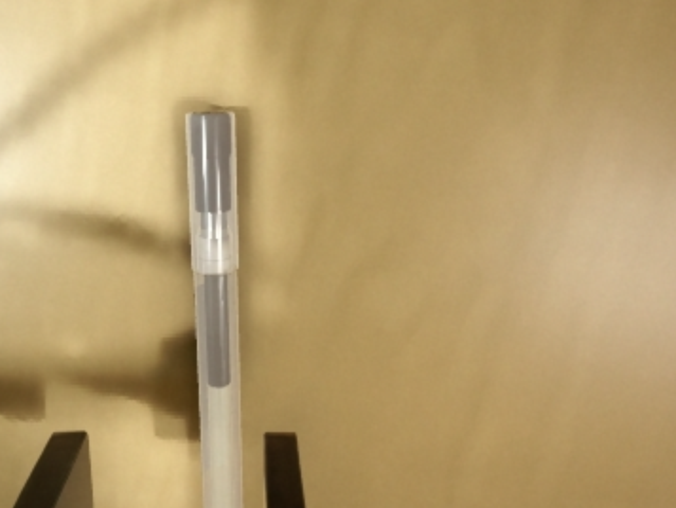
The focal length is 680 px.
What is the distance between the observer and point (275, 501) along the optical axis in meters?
0.122

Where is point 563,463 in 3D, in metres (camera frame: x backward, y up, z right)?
(-0.189, -0.055, 0.058)

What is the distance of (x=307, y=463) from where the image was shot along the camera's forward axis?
18.1 cm

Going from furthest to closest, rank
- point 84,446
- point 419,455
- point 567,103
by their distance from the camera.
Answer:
1. point 419,455
2. point 567,103
3. point 84,446

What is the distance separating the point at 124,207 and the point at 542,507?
13.5 centimetres

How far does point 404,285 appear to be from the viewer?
0.171 m

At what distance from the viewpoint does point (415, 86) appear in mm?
158

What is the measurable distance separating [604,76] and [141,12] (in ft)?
0.344

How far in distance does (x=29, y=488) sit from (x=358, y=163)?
3.85 inches

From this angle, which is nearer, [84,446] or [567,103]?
[84,446]

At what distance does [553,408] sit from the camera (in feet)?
0.604

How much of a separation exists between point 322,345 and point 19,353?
7.7 cm

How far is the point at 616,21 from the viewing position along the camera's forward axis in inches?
6.28

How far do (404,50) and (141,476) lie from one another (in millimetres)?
126

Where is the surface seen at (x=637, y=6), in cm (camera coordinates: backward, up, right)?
(-15.9, 5.4, 6.5)

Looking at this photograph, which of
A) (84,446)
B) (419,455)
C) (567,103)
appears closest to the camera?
(84,446)

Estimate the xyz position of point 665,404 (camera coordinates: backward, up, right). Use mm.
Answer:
(-187, -38, 82)

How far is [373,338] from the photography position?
0.174 m

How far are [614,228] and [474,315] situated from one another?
38 millimetres

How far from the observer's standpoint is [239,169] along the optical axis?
0.159 m

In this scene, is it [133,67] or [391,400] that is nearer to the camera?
[133,67]

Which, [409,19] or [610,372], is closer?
[409,19]

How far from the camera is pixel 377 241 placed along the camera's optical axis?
167mm
